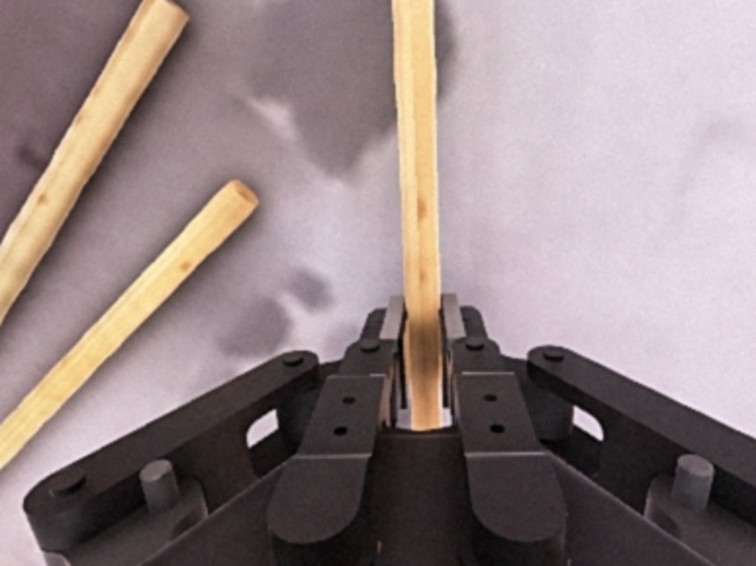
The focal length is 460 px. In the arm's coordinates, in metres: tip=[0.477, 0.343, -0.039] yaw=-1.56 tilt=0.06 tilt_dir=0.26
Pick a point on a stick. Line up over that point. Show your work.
Stick: pixel (73, 367)
Where the gripper would land: (426, 299)
Offset right in the image: about -0.142 m
Offset up in the image: about -0.021 m
Image right, in the arm's axes = (cos(yaw), sin(yaw)) = (cos(-1.56), sin(-1.56)) = (0.011, -1.000)
Image up, in the arm's axes = (-sin(yaw), cos(yaw)) = (1.000, 0.011)
Move = offset right * image right + offset up * image up = -0.142 * (0.011, -1.000) + (-0.021) * (1.000, 0.011) = (-0.023, 0.142) m
Target = tip + move = (0.477, 0.343) + (-0.023, 0.142) = (0.454, 0.485) m
Distance to move = sqrt((-0.023)^2 + 0.142^2) = 0.144 m
Lined up to begin with (within 0.02 m)? 0.144 >= 0.02, so no
